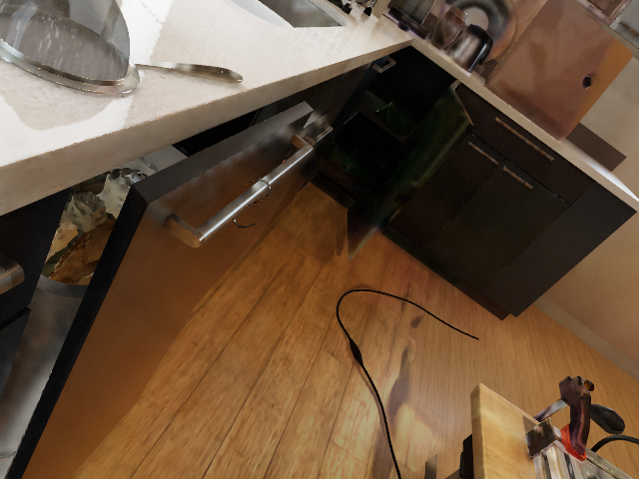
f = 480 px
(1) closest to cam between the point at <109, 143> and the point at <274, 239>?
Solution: point at <109, 143>
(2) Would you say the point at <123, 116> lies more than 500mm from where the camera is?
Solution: No
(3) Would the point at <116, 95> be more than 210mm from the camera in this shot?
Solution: Yes
